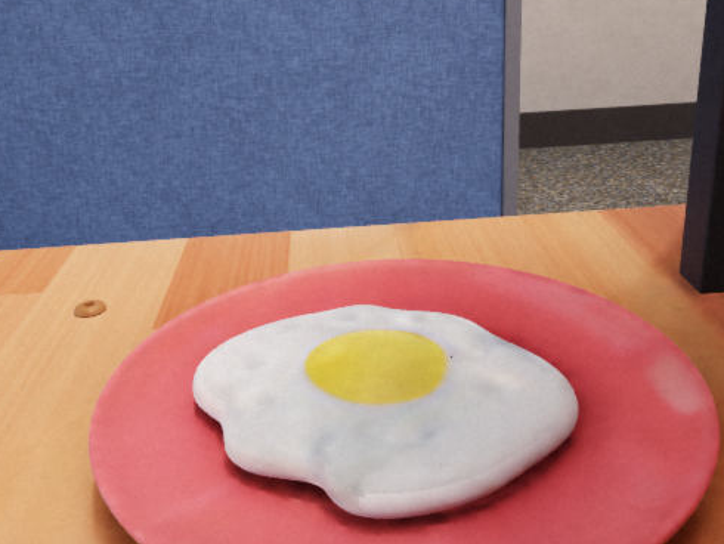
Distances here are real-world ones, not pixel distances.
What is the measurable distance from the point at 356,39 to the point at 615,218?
1044 mm

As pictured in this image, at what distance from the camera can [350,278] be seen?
0.168 m

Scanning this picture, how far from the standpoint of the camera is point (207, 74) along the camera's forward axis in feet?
3.990

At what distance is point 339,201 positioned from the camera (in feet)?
4.300

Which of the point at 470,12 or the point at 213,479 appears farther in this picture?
the point at 470,12

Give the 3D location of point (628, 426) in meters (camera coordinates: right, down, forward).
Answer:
(0.039, 0.023, 0.119)

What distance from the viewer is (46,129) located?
4.058 ft

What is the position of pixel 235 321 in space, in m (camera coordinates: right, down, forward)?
(-0.024, 0.009, 0.155)

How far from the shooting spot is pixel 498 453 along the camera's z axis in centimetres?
10.7

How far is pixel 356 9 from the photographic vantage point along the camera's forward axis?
1.189m

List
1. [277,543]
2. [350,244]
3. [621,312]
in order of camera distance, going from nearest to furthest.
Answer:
[277,543]
[621,312]
[350,244]

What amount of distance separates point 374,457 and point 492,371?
0.092 ft

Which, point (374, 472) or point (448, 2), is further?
point (448, 2)

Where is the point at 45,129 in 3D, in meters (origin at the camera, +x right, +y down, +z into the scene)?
(-0.489, -0.221, 1.237)

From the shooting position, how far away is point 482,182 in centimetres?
131.1

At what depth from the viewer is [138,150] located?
1258mm

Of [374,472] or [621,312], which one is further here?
[621,312]

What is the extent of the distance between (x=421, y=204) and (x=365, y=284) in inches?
45.82

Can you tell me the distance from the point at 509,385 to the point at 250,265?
0.100 meters

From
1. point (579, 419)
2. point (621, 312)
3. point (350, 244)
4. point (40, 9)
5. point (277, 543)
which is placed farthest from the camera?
point (40, 9)

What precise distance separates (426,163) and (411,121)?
7.3 cm

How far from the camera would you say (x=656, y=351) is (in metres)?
0.134

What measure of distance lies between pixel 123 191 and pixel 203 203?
0.127m
